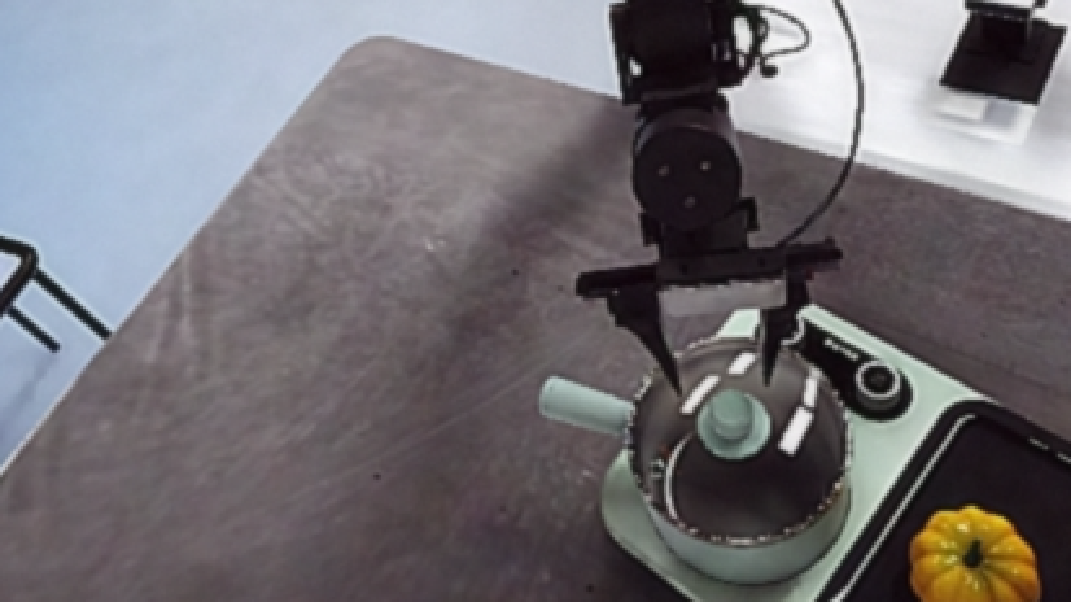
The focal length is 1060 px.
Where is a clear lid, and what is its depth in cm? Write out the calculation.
Pixel: (683, 447)
Edge pixels: (624, 439), (850, 439)
Size in the image = 850 - 624 = 226 px
Actual size ≈ 15.7 cm
Distance = focal length · actual size / size in the image = 1060 · 15.7 / 226 = 73.6 cm
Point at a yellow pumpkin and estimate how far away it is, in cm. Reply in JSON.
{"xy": [986, 574], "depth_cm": 70.0}
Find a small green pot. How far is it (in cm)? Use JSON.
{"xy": [815, 535], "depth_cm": 73.4}
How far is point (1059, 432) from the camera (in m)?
0.844
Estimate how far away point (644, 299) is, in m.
0.687
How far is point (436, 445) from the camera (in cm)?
97.2
